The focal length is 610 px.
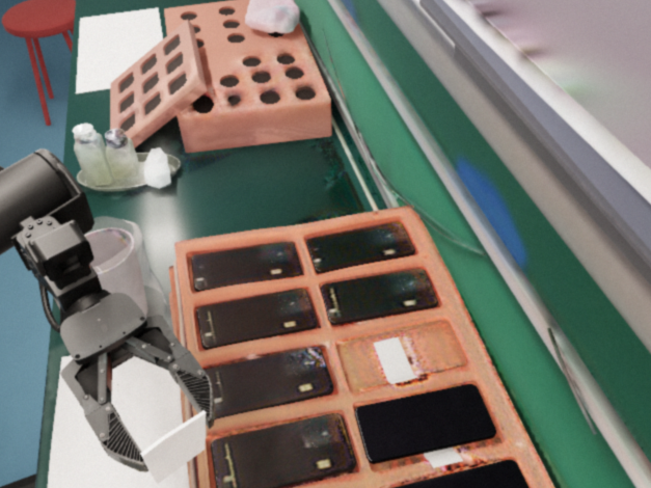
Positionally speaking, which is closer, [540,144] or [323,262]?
[540,144]

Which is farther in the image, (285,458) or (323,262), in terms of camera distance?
(323,262)

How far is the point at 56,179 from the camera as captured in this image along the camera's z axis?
676 millimetres

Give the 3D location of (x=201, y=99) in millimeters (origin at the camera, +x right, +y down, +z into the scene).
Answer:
(-266, -311, 1316)

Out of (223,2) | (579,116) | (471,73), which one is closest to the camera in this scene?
(579,116)

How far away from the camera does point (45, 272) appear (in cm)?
53.0

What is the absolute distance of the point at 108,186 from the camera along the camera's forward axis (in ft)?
4.076

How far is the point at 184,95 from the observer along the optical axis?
4.070 feet

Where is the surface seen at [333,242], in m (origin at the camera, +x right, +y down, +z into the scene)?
(0.013, -0.002, 0.960)

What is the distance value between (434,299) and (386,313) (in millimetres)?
74

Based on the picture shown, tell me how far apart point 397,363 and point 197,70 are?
2.577ft

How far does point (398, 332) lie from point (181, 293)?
316 millimetres

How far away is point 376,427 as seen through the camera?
0.731 m

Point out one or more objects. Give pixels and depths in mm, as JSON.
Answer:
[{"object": "orange tray", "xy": [429, 346], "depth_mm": 827}, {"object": "small pink rack", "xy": [152, 91], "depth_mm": 1337}]

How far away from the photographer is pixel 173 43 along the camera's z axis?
1427 mm

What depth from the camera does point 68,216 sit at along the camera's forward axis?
669 millimetres

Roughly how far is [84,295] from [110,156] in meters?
0.677

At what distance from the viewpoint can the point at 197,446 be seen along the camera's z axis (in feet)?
1.993
